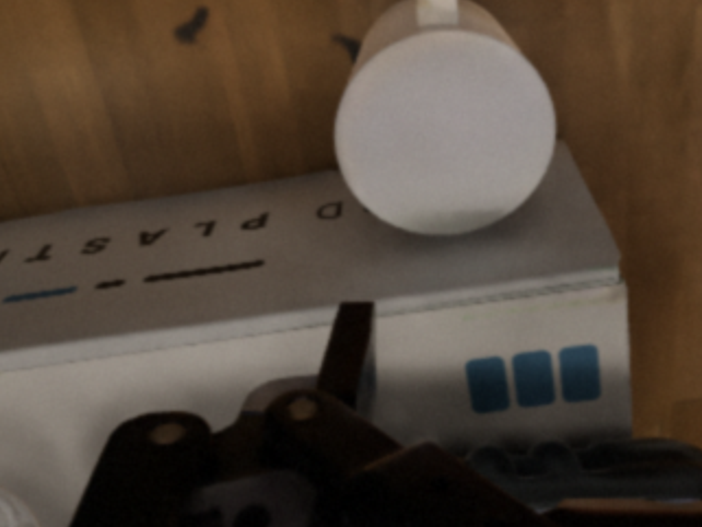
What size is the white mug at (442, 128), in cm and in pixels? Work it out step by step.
Real size ≈ 8.7 cm
Opposite edges: (380, 16), (494, 220)
Size in pixels = sqrt((494 - 380)^2 + (220 - 16)^2) = 234 px
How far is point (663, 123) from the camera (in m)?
0.33
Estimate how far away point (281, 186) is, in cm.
33.3
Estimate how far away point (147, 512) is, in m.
0.09
